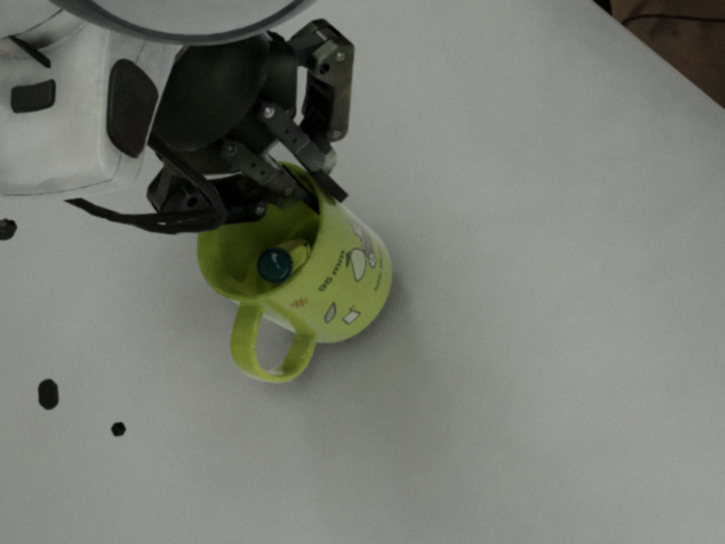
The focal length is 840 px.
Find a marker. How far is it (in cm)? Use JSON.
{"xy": [278, 259], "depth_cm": 44.9}
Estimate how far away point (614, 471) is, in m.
0.468
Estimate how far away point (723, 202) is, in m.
0.502
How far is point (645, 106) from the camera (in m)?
0.545
